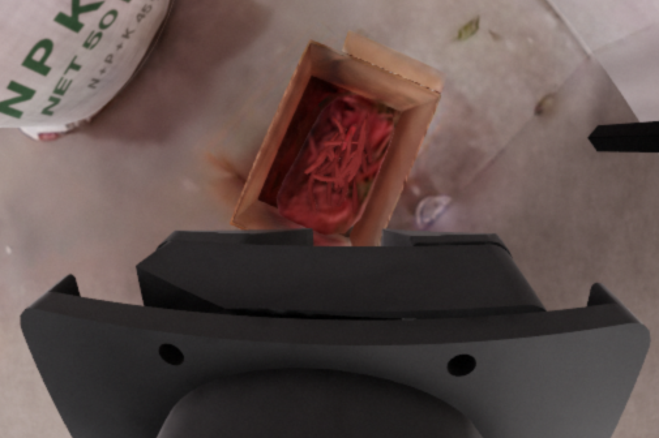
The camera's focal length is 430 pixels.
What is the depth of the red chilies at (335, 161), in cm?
68.0
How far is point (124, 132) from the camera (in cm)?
69.2
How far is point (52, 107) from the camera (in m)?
0.482
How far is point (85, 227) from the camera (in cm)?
68.6
